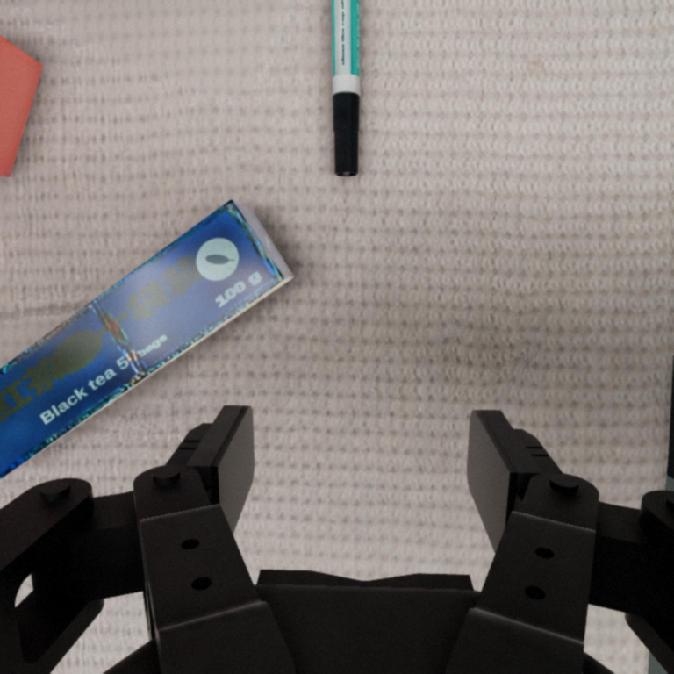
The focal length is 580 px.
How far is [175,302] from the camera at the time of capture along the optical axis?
1.010 ft

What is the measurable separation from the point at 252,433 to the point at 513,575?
0.090 metres

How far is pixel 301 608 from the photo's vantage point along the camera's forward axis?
7.7 centimetres

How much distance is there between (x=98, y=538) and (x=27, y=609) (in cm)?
1.8

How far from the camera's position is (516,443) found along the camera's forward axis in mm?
127

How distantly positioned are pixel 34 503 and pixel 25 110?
12.71 inches

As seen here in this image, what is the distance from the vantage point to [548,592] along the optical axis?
71mm

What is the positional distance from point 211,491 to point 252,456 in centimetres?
3.6

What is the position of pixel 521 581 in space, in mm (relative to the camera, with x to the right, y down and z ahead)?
(23, 31, 73)

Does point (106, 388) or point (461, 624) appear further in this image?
point (106, 388)

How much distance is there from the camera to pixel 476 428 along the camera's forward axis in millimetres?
143

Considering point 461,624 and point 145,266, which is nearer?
point 461,624

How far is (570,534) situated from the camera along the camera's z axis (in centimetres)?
8.3

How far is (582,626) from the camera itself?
0.066 m

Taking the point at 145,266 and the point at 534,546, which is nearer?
the point at 534,546

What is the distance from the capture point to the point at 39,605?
0.103m

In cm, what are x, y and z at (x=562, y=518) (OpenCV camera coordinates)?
(3.8, 3.0, 9.7)
